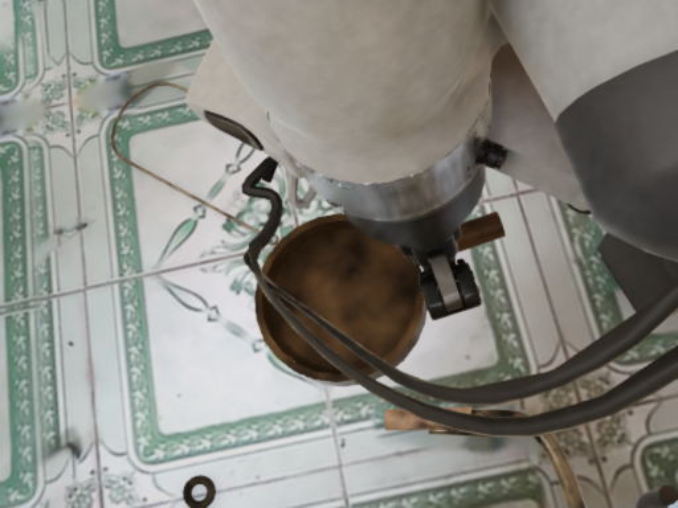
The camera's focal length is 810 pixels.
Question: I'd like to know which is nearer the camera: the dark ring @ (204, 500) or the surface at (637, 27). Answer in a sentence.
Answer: In this photo, of the dark ring @ (204, 500) and the surface at (637, 27), the one closer to the camera is the surface at (637, 27).

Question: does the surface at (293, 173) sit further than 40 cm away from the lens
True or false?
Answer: false

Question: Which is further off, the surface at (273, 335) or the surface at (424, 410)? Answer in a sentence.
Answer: Of the two, the surface at (273, 335) and the surface at (424, 410), the farther is the surface at (273, 335).

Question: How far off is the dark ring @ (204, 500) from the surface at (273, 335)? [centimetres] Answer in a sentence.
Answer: Measured in 3D, the distance from the surface at (273, 335) to the dark ring @ (204, 500) is 52.1 cm.

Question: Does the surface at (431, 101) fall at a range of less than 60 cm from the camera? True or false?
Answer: true

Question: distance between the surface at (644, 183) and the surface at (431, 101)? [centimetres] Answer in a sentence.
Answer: The straight-line distance between the surface at (644, 183) and the surface at (431, 101) is 7.5 cm.

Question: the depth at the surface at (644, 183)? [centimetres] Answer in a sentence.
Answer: The camera's distance to the surface at (644, 183) comes out to 20.0 cm.

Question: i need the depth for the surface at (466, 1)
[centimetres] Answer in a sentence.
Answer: The surface at (466, 1) lies at roughly 22.5 cm from the camera.

